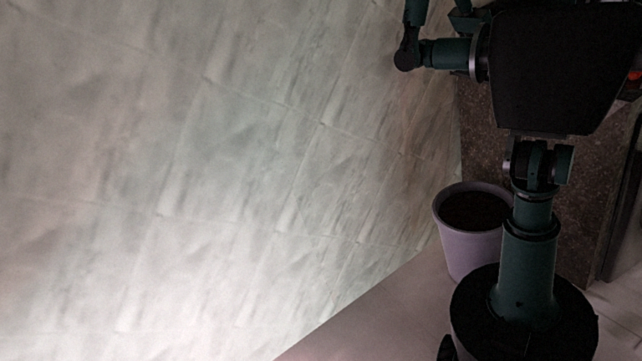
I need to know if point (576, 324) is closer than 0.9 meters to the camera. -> no
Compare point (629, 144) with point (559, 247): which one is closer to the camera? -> point (629, 144)
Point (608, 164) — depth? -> 1.32 meters
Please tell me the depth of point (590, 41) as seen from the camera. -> 0.89 meters
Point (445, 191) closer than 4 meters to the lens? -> yes
